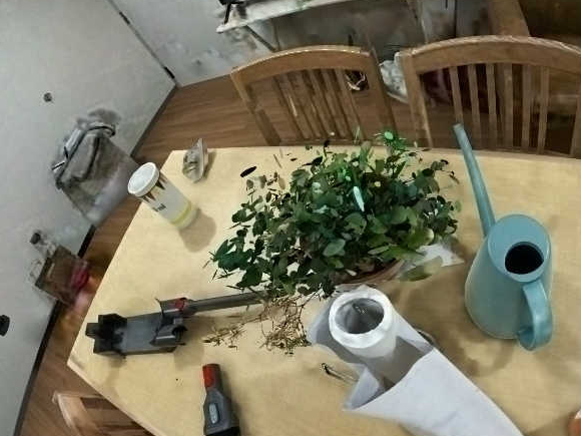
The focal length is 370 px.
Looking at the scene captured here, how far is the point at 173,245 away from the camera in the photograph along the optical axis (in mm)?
926

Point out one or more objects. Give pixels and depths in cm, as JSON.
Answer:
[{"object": "teal watering can", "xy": [521, 253], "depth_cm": 52.9}, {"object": "white container", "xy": [155, 182], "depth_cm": 82.9}, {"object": "green plant", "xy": [367, 211], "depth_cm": 50.2}]

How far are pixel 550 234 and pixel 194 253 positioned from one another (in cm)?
75.8

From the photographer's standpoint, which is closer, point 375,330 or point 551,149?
point 375,330

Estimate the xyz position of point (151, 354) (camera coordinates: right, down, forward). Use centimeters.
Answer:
(-31.8, 30.4, 76.9)

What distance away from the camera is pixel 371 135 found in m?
1.86

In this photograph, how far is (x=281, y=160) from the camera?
35.95 inches

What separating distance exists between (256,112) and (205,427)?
37.02 inches

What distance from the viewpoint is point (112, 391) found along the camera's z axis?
0.76m

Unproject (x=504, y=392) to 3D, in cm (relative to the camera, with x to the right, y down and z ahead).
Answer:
(31.2, 25.4, 44.3)

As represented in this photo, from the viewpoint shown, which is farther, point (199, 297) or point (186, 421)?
point (199, 297)

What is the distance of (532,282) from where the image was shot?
0.38 m

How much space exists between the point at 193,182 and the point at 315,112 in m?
0.43

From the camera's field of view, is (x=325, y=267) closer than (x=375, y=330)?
No

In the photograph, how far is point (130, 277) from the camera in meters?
0.94

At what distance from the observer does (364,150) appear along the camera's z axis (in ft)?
2.23

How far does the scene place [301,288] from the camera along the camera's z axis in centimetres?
50.8

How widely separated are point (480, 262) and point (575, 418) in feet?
0.88
